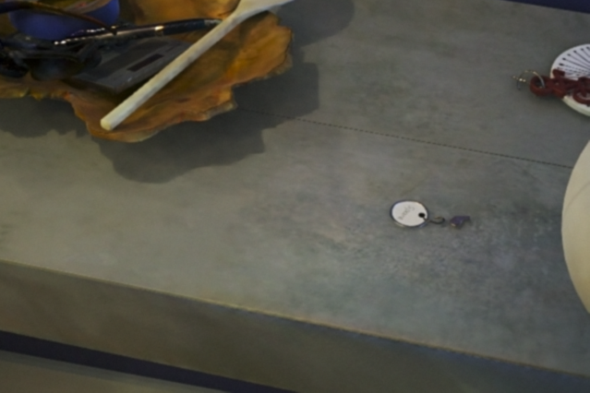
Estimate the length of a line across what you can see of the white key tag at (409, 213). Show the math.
True size ≈ 4.4 cm
Endpoints: (389, 211), (444, 219)
Size in the image = √((444 - 389)² + (219 - 211)²) = 56 px
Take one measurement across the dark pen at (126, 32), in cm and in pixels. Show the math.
True size ≈ 14.4 cm
Endpoints: (54, 42), (222, 19)
Size in the image = √((222 - 54)² + (42 - 19)²) = 170 px
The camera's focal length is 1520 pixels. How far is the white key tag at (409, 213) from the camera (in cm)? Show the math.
Distance from the camera = focal length · true size / size in the image = 1520 · 4.4 / 56 = 119.4 cm
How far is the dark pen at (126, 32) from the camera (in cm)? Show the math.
Distance from the camera = focal length · true size / size in the image = 1520 · 14.4 / 170 = 128.8 cm
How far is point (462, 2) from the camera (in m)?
1.425
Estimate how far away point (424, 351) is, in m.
1.106
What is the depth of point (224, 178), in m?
1.230
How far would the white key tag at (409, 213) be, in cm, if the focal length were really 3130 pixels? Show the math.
Distance from the camera = focal length · true size / size in the image = 3130 · 4.4 / 56 = 245.9 cm
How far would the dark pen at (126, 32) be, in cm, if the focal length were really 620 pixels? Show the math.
Distance from the camera = focal length · true size / size in the image = 620 · 14.4 / 170 = 52.5 cm
